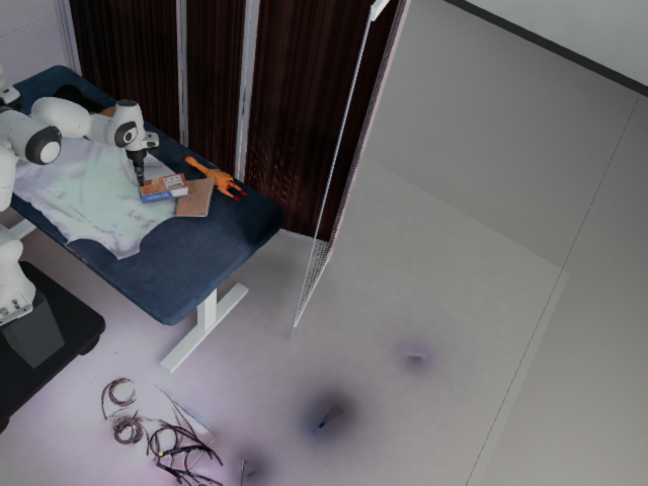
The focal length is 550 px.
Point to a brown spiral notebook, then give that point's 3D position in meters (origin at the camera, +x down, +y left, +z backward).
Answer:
(198,204), at (-0.158, 0.506, -2.247)

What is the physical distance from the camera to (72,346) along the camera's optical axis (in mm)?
2413

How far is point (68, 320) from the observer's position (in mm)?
2484

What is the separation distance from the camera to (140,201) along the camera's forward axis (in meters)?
2.25

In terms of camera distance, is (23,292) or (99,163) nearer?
(23,292)

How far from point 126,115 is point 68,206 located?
19.48 inches

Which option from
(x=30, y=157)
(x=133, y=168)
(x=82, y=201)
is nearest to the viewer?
(x=30, y=157)

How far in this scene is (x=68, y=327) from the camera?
2463 mm

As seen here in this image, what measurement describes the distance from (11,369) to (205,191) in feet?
3.59

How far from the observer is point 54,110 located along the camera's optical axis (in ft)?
5.23

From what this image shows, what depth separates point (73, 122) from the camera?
65.25 inches

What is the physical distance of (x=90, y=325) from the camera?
2487 mm

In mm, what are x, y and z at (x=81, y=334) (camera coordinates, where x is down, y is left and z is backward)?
(405, 1072, -2453)

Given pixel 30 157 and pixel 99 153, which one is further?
pixel 99 153

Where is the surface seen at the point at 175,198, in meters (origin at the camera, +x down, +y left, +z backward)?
(-0.182, 0.612, -2.287)

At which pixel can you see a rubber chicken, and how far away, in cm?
[219, 175], 233.0 cm

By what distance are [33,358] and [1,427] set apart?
42.1 cm

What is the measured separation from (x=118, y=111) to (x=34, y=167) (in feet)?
1.95

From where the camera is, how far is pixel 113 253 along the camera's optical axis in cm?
207.6
